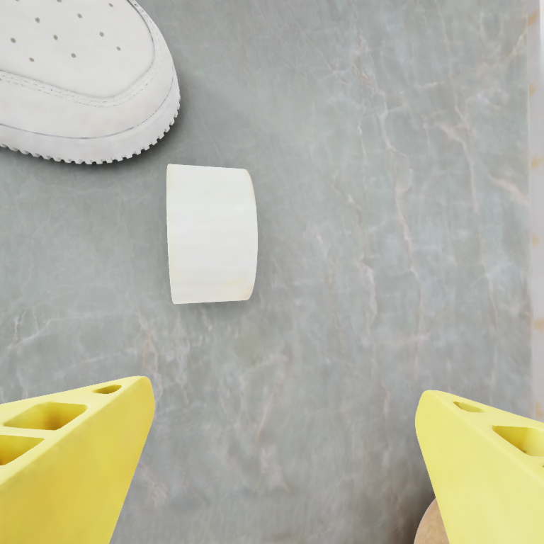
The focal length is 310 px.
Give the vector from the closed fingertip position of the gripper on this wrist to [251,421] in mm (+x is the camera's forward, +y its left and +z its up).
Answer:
(94, 16, -52)

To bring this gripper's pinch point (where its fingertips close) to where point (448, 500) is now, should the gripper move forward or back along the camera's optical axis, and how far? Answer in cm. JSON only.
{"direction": "back", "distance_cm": 1.8}

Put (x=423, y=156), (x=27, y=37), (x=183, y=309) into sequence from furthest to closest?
(x=423, y=156) → (x=183, y=309) → (x=27, y=37)

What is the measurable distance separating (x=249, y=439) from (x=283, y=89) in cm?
22.7

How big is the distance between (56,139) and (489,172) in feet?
0.989

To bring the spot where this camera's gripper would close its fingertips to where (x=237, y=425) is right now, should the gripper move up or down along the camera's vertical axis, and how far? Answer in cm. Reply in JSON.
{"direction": "down", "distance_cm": 5.3}

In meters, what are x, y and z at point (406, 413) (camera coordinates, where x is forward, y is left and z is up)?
(0.213, -0.093, -0.098)

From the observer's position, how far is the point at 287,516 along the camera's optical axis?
0.186 meters

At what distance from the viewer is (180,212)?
0.393 ft

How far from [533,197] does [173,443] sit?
0.351 metres

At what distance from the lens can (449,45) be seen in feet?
0.831

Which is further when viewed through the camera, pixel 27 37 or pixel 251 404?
pixel 251 404

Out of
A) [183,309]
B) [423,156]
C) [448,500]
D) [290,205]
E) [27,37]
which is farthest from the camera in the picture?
[423,156]

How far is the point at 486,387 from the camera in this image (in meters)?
0.233

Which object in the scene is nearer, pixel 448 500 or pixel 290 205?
pixel 448 500

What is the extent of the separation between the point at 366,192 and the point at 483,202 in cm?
10.6

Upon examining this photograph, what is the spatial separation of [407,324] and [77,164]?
0.762 ft

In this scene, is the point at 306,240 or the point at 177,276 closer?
the point at 177,276

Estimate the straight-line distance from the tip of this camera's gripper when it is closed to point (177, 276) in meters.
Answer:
0.065

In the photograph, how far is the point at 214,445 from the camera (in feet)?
0.586

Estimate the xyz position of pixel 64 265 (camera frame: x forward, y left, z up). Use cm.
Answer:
(16.7, 11.2, 0.3)

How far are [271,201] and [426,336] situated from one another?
14.6cm

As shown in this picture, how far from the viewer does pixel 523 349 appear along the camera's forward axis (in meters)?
0.246

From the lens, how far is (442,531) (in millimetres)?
168

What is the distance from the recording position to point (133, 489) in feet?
0.544

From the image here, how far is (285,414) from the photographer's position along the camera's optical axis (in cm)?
19.1

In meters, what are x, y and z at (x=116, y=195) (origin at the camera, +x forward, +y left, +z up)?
(0.177, 0.089, 0.044)
